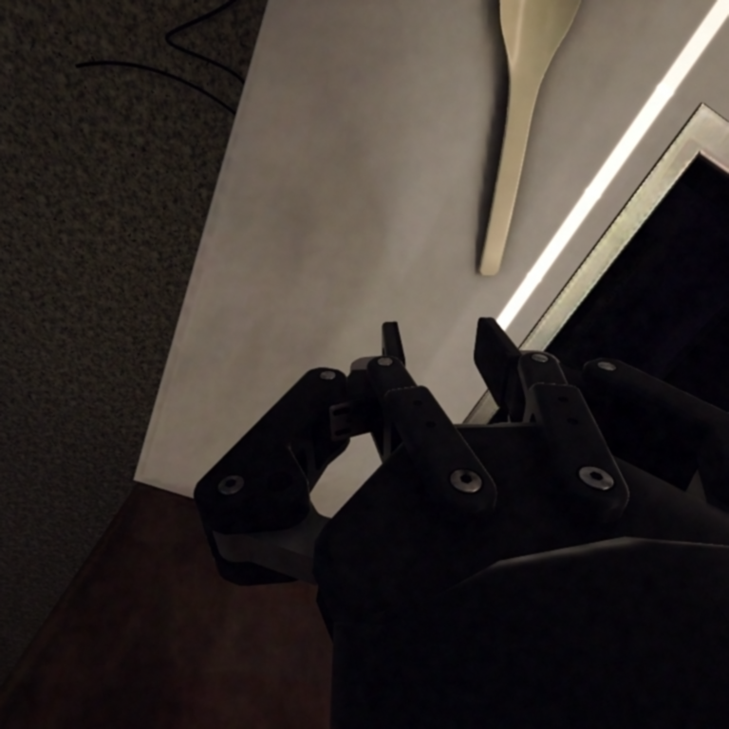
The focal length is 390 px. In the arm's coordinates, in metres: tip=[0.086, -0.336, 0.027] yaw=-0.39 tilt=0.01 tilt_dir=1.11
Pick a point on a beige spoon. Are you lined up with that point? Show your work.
Beige spoon: pixel (527, 39)
Going straight down, the gripper lands at: (415, 288)
Offset right in the picture ≈ 0.045 m
Offset up in the picture ≈ 0.116 m
Picture right, in the arm's axes = (cos(yaw), sin(yaw)) = (cos(-0.39), sin(-0.39)) = (0.925, -0.380)
Picture up, in the arm's axes = (-sin(yaw), cos(yaw)) = (0.380, 0.925)
Move = offset right · picture right + offset up · picture up = 0.045 · (0.925, -0.380) + 0.116 · (0.380, 0.925) = (0.086, 0.090) m
Target = tip + move = (0.086, -0.336) + (0.086, 0.090) = (0.172, -0.246) m
Length of the move = √(0.086² + 0.090²) = 0.124 m
Lined up (within 0.02 m)? 0.124 ≥ 0.02, so no
